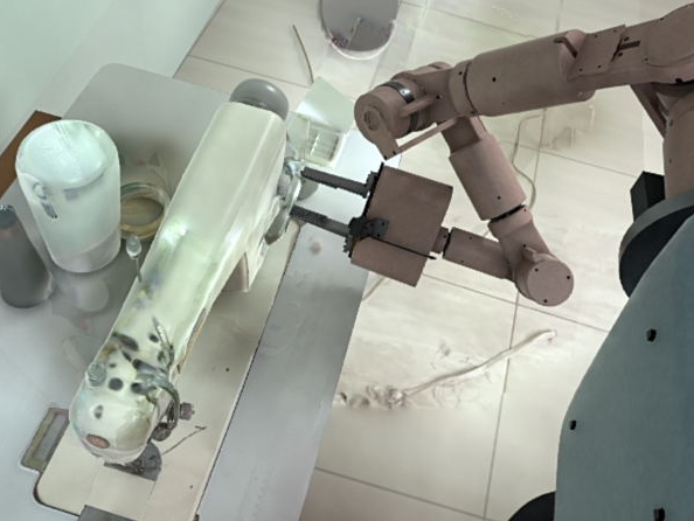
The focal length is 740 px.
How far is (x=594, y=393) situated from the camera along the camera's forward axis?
52.0 centimetres

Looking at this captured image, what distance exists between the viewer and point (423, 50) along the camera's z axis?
8.486ft

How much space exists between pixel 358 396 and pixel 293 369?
0.850m

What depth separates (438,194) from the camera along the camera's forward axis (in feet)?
3.134

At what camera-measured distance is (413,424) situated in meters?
1.791

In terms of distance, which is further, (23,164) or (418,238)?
(418,238)

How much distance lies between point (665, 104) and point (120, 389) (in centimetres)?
56.7

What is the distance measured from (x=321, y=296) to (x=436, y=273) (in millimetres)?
1030

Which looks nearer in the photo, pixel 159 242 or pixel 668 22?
pixel 668 22

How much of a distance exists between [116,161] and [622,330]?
66.3cm

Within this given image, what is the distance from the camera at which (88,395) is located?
0.696 metres

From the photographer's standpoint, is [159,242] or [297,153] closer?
[159,242]

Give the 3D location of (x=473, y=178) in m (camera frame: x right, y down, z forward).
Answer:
(0.160, -0.104, 0.932)

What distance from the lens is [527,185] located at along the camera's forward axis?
7.495ft

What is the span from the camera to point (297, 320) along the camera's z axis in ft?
3.369

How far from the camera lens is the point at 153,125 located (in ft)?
3.907

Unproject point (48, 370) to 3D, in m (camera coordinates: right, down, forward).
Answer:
(-0.370, 0.135, 0.937)
